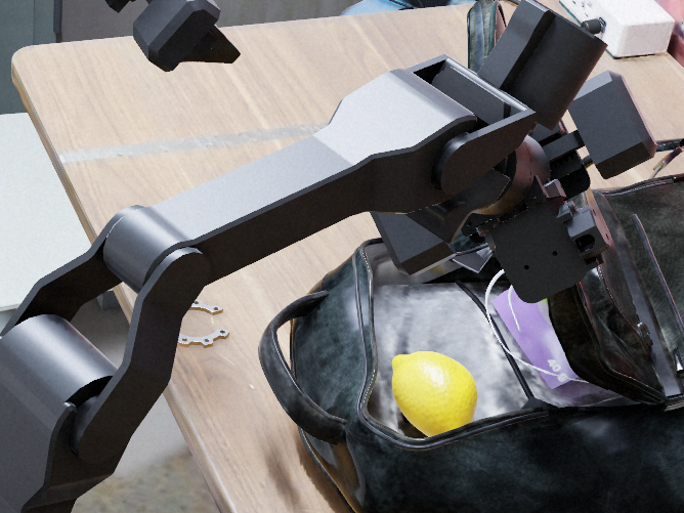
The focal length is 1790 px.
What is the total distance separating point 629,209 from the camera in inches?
60.17

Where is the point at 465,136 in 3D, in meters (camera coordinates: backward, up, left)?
(-0.993, 0.066, -0.068)

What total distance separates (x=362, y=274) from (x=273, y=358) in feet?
0.419

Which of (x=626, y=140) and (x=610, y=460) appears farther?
(x=610, y=460)

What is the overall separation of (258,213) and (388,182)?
0.293ft

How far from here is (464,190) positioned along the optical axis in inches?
41.16

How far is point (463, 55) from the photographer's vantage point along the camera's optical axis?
6.554ft

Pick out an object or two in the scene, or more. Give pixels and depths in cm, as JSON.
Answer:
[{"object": "white power outlet box", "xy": [597, 1], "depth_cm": 204.2}, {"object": "yellow lemon", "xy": [430, 401], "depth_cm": 137.2}]

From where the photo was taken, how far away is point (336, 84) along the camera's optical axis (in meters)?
1.916

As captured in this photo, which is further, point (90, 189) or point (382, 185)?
point (90, 189)

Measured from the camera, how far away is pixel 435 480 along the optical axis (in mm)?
1322

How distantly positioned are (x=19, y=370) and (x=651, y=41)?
1.273 metres

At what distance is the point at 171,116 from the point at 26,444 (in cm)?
95.1

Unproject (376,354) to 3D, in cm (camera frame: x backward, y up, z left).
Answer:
(-139.9, -7.7, -2.7)

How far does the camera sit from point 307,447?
1410 mm

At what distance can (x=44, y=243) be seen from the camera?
9.164 feet

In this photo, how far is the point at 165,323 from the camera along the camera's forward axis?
2.987 feet

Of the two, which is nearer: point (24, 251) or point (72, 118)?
point (72, 118)
